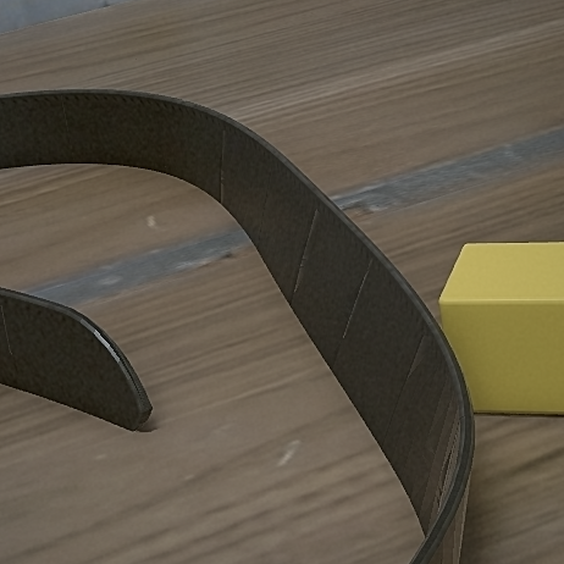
front-most of the dark belt @ 431,401, point 51,55 - The dark belt @ 431,401
point 465,332 z-depth - 292 millimeters
measured distance the dark belt @ 431,401 to point 392,128 - 191 millimeters
measured depth of point 452,245 - 373 millimeters
dist point 51,55 to point 530,438 - 344 millimeters
camera-to-point 274,249 distance - 374 millimeters
closer to camera (point 392,128 vs point 126,449) - Point 126,449
point 530,438 z-depth - 290 millimeters
